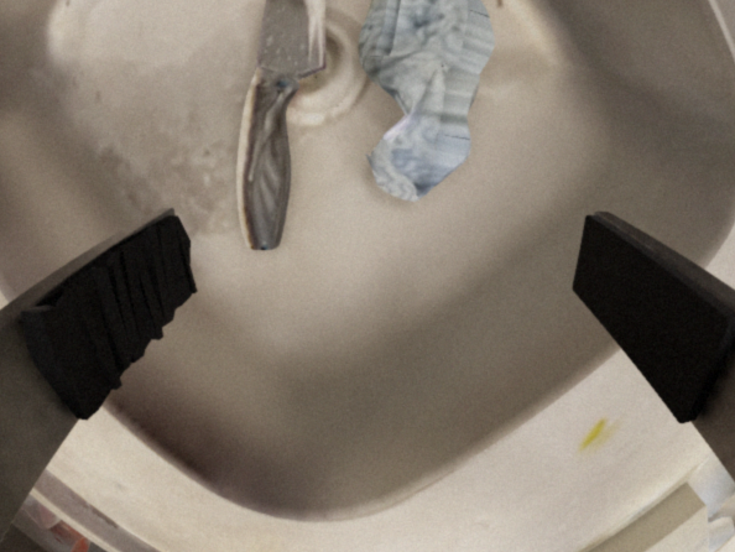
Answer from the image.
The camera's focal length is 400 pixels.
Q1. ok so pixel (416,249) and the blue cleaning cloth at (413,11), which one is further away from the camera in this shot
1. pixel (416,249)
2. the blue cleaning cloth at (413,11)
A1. 1

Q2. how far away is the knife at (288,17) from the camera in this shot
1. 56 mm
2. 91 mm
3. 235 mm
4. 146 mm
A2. 3

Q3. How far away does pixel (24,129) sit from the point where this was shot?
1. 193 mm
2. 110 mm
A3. 1

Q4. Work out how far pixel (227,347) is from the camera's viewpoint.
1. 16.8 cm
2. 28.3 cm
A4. 2

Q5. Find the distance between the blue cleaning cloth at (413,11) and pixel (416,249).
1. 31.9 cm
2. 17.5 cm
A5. 2

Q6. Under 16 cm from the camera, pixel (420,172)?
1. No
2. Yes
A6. 1

